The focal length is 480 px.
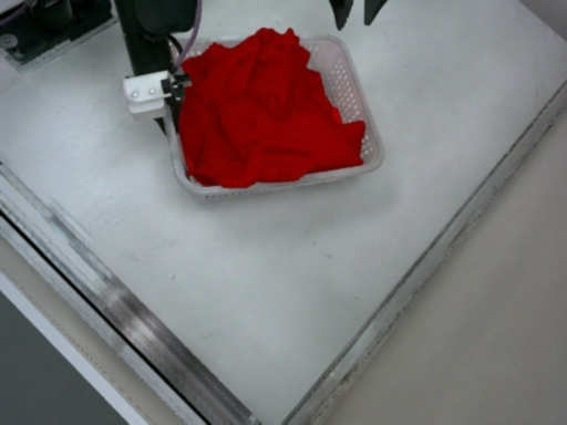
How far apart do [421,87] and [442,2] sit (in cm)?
25.8

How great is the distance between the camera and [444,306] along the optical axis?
26.55 inches

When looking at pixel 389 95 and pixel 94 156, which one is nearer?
pixel 94 156

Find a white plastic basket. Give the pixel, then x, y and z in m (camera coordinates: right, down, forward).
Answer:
(374, 158), at (0.149, -0.087, 0.780)

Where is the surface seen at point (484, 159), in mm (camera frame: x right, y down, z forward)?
(401, -105, 957)

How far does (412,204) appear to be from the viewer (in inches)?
34.80

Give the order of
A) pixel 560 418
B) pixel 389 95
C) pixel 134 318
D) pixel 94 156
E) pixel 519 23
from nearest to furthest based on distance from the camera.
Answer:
pixel 560 418
pixel 134 318
pixel 94 156
pixel 389 95
pixel 519 23

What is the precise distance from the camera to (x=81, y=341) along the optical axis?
598mm

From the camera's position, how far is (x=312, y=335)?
0.757 meters

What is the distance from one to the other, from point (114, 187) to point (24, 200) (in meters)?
0.135

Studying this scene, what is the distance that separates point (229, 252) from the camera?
77.6cm

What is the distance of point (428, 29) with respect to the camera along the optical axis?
1054mm

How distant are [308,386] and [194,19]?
538mm

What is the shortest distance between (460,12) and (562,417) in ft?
3.300

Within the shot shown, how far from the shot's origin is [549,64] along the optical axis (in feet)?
3.601

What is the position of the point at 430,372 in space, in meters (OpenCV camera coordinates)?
(0.165, 0.180, 0.541)

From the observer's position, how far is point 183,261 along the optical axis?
0.755 meters

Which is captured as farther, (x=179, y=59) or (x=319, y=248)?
(x=319, y=248)
